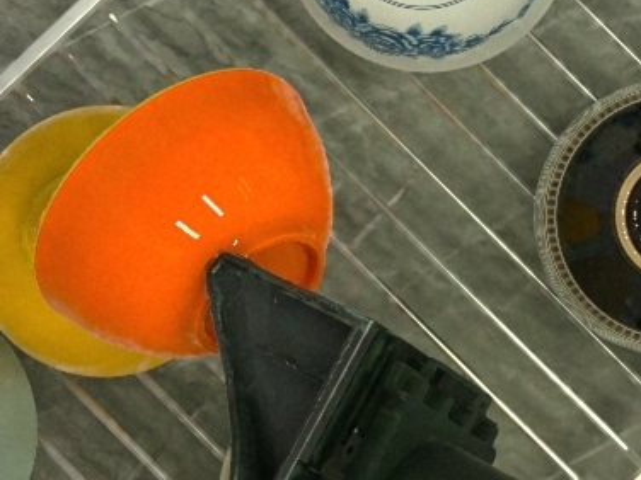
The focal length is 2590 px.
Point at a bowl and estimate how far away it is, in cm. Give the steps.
Position in the image: (155, 217)
Opposite edges: (54, 310), (318, 136)
Span in pixels = √((318 - 54)² + (310 - 136)²) = 316 px
Physical span ≈ 11.2 cm
Distance from the camera = focal length × physical span / span in pixels = 2590 × 11.2 / 316 = 91.8 cm
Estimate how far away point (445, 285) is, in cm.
110.9
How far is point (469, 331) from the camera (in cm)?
110.8
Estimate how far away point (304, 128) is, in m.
0.93
